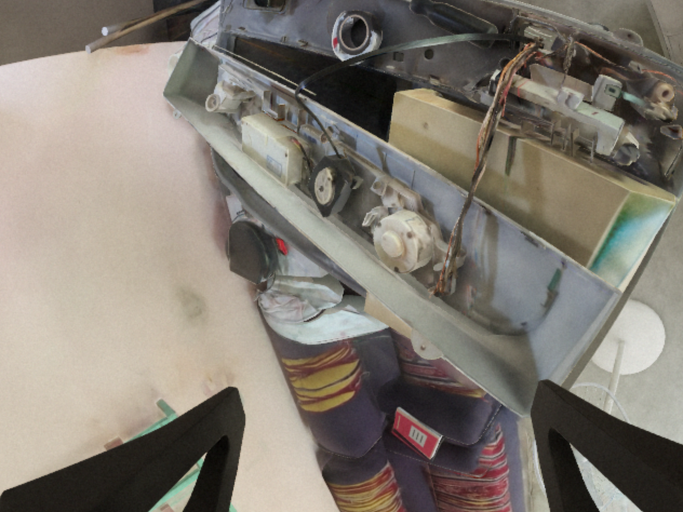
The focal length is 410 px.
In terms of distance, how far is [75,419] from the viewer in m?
1.113

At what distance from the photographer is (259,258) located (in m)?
1.327

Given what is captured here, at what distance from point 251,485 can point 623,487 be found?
189.2cm

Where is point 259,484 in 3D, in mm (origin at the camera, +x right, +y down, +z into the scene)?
(-396, 1029, 1641)

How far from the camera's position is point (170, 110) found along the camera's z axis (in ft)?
4.534

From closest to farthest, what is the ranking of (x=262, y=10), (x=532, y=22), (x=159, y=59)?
1. (x=532, y=22)
2. (x=262, y=10)
3. (x=159, y=59)

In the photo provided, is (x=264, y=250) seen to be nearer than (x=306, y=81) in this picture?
No

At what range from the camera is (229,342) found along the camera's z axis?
1.585 m

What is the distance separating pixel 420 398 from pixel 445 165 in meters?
1.462

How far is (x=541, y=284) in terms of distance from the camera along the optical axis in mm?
305

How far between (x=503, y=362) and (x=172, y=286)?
1.349 meters

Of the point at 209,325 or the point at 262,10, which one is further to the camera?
the point at 209,325

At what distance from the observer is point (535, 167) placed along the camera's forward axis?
0.976 ft

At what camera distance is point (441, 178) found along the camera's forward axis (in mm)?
329

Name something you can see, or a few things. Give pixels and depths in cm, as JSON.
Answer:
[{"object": "red book", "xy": [429, 438], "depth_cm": 162.1}, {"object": "flat cable", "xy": [386, 49], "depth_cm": 32.1}]

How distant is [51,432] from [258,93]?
1290 millimetres

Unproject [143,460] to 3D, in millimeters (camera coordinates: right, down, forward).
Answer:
(-40, 40, 67)

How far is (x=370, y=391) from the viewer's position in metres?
1.787
